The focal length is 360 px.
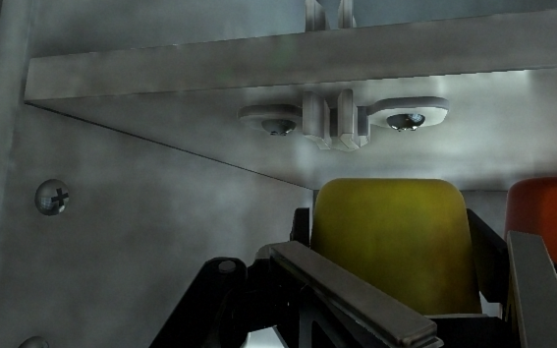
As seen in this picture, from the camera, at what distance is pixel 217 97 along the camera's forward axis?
0.225 ft

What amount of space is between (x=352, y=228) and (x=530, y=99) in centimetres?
7.5

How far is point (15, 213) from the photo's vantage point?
0.076 metres

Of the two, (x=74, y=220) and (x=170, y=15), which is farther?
(x=170, y=15)

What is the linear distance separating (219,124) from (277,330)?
0.228 ft

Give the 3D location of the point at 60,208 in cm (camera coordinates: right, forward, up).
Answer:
(-4.6, 8.4, -0.7)

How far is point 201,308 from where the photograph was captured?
0.316 feet

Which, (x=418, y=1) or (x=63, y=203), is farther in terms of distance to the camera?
(x=418, y=1)

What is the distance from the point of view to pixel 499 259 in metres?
0.121

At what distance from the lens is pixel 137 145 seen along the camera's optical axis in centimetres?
10.9

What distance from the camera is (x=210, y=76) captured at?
6.4cm

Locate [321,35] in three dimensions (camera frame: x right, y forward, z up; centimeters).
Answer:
(0.7, 5.8, 2.3)

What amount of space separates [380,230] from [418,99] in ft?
0.222

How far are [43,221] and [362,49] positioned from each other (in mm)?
74

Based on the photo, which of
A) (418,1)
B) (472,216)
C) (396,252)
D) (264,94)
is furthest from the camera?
(418,1)

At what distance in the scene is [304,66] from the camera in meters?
0.059

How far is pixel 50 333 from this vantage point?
84 mm

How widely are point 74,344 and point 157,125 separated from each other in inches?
2.11

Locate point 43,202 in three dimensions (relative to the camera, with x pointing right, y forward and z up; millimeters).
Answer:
(-48, 80, -5)

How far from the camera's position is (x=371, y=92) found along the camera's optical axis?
2.43 inches

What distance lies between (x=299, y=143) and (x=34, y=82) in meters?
0.065

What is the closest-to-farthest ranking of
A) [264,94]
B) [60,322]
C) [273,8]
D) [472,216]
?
[264,94] < [60,322] < [472,216] < [273,8]

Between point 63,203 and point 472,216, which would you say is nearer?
point 63,203
